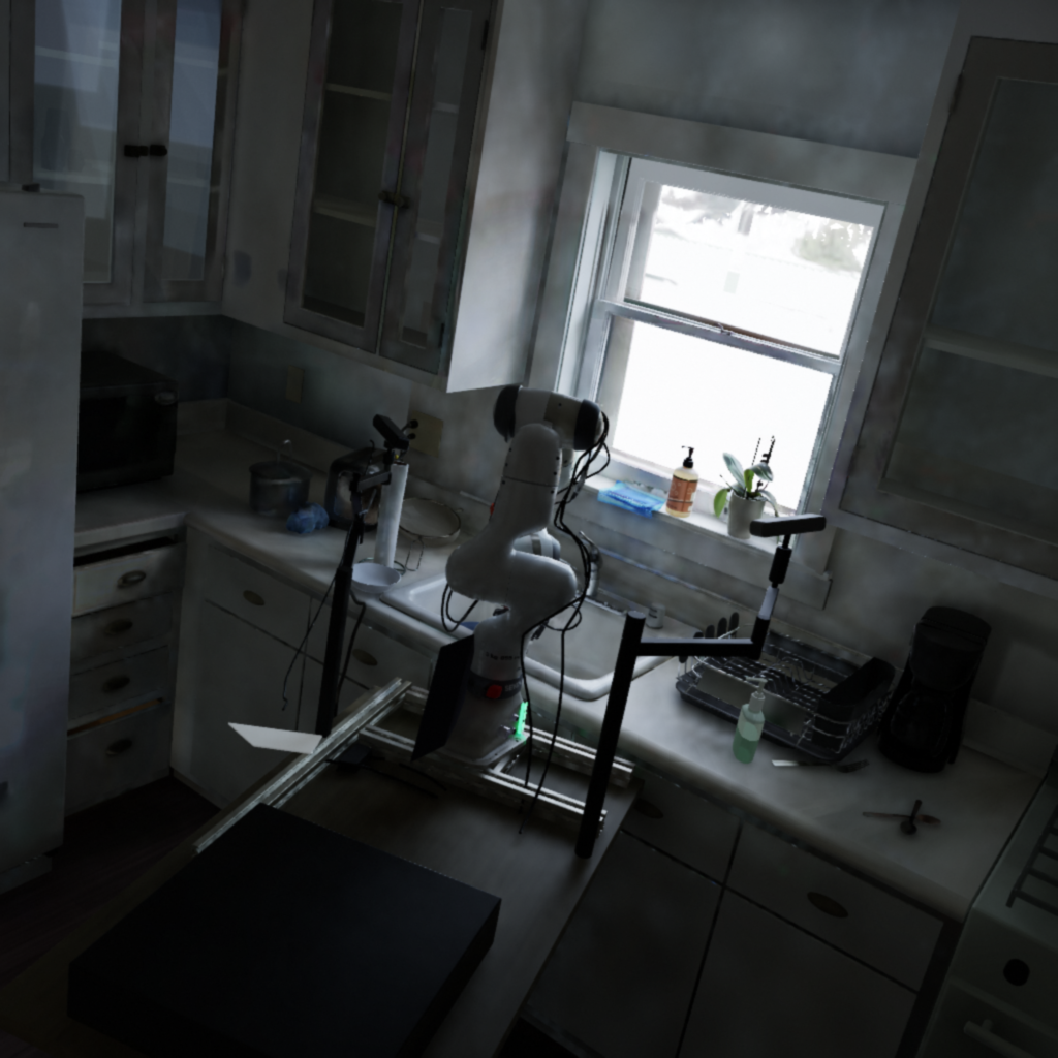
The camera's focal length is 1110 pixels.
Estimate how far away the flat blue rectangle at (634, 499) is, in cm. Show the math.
Actual size: about 17.3 cm
Opposite edges: (601, 488), (661, 508)
Size in pixels = sqrt((661 - 601)^2 + (508 - 488)^2) = 63 px
Distance = focal length * actual size / size in pixels = 1110 * 17.3 / 63 = 304.8 cm
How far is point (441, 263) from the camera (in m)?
2.737
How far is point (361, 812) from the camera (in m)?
2.005
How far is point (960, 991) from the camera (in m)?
1.918
